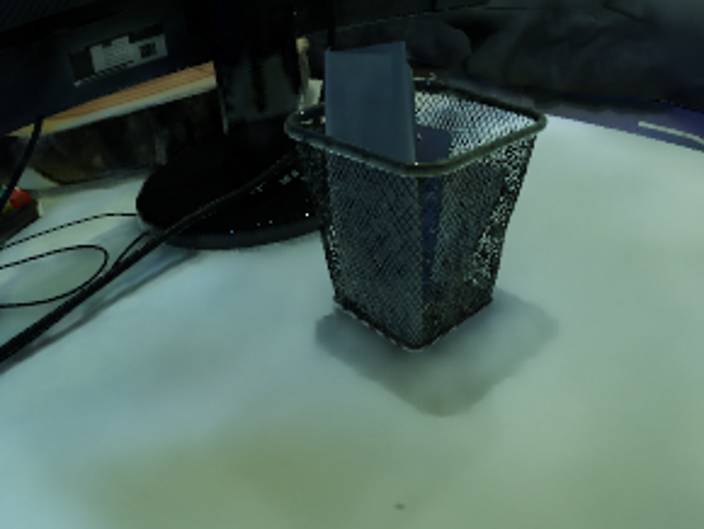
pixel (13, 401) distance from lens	32 centimetres
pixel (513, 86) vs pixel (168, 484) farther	Pixel (513, 86)
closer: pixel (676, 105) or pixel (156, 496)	Pixel (156, 496)
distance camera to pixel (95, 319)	37 centimetres
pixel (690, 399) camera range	28 centimetres
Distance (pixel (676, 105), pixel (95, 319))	168 centimetres
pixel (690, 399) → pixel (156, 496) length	25 centimetres
